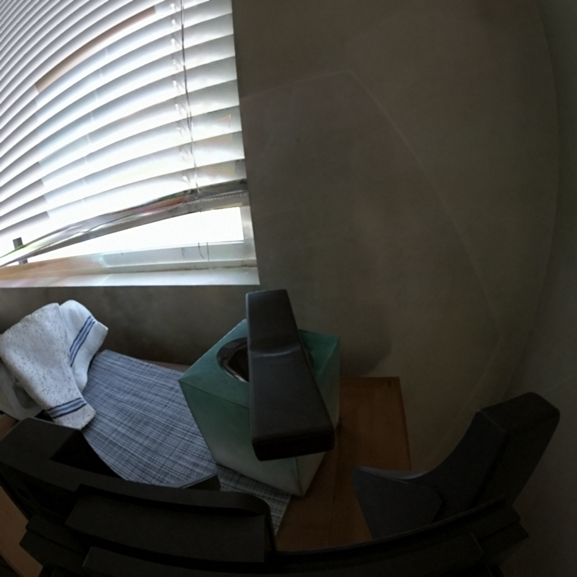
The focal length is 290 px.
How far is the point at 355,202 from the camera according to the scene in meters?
0.368

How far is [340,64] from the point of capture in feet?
0.953

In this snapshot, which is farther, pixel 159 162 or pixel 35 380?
pixel 159 162

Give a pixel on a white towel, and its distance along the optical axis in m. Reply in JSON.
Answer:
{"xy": [50, 363], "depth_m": 0.333}

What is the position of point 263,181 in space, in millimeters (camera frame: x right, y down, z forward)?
(-35, -149, 379)

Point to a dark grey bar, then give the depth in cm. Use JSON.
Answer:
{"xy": [280, 382], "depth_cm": 18.2}

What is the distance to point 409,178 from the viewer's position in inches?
13.37

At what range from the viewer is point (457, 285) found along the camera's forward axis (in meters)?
0.386

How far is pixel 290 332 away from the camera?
0.786 ft

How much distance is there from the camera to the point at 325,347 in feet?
0.835

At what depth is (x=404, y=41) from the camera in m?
0.257

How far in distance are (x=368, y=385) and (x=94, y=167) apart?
0.639 m

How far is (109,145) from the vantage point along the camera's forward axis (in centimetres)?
41.6

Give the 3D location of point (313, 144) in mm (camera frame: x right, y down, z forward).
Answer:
(32, -191, 346)

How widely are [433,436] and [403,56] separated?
714 mm

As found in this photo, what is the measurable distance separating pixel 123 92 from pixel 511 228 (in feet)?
2.298

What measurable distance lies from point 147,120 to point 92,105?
167mm

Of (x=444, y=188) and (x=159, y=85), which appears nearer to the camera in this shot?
(x=444, y=188)

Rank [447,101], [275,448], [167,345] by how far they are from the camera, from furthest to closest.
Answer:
[167,345] → [447,101] → [275,448]
